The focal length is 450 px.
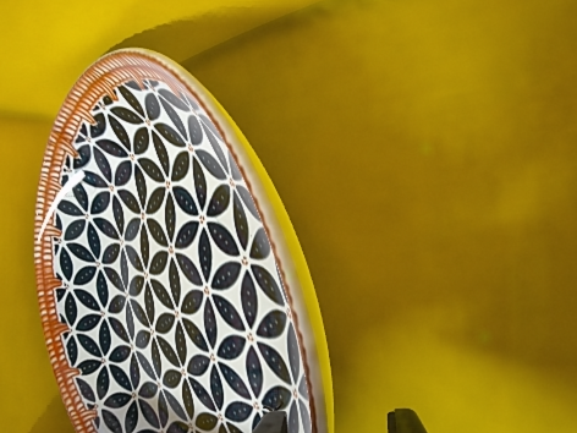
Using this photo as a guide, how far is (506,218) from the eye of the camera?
0.322 ft

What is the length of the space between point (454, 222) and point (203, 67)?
11.8 cm

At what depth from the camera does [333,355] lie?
13.8 centimetres

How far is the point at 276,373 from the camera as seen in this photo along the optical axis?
0.143 m

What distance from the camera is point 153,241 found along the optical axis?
0.190 metres

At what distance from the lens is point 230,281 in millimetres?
156

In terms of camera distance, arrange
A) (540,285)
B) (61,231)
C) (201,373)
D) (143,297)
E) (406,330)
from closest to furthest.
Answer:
1. (540,285)
2. (406,330)
3. (201,373)
4. (143,297)
5. (61,231)

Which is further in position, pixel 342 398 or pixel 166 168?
pixel 166 168

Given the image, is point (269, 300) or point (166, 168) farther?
point (166, 168)

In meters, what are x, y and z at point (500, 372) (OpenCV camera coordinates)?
(0.052, 0.040, 0.101)

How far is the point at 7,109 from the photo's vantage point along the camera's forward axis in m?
0.231

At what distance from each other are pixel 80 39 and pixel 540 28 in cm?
14.9

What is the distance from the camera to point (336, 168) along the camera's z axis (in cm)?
13.2

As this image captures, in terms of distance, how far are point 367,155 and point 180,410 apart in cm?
14.3

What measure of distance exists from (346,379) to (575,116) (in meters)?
0.100

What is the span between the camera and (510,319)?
9.9 cm

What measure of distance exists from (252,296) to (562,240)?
97 millimetres

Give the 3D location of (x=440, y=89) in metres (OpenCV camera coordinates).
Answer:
(0.038, -0.032, 0.107)

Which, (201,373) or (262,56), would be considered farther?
(201,373)

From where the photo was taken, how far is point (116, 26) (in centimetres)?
13.8

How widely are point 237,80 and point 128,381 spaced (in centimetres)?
15.9

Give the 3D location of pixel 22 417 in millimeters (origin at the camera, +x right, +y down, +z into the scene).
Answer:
(-167, 124, 231)

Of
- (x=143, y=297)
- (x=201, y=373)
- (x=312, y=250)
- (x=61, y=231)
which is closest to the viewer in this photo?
(x=312, y=250)
